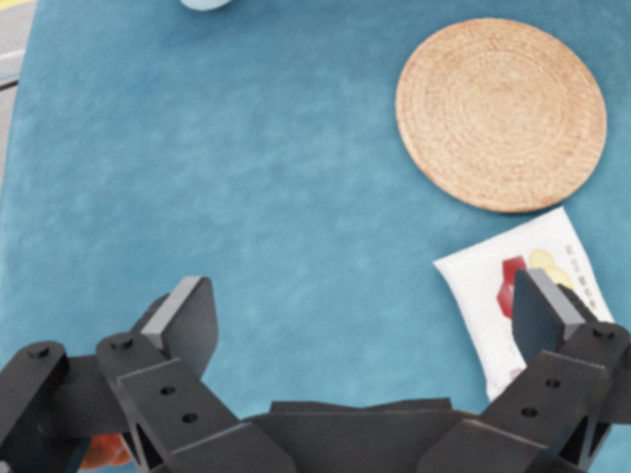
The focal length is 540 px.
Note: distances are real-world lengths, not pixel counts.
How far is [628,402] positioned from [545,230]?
0.226 metres

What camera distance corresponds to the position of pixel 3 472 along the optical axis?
0.069 metres

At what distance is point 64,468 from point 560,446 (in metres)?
0.093

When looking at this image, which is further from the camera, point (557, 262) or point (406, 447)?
point (557, 262)

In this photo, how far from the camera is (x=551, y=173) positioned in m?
0.337

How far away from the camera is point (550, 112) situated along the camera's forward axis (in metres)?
0.348

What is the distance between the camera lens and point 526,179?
1.109 feet

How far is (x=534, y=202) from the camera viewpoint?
1.092 ft

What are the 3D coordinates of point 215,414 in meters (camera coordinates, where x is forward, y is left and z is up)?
(0.078, 0.015, -0.027)

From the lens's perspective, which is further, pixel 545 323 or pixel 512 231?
pixel 512 231

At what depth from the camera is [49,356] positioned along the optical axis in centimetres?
10.4

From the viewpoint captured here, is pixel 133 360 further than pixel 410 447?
Yes

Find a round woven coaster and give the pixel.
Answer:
(476, 97)

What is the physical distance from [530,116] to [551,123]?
0.016 meters

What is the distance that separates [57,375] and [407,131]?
30.0 centimetres

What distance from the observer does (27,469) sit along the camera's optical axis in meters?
0.082

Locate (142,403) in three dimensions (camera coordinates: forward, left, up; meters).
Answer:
(0.080, 0.028, -0.027)

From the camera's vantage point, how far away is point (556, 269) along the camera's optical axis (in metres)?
0.297
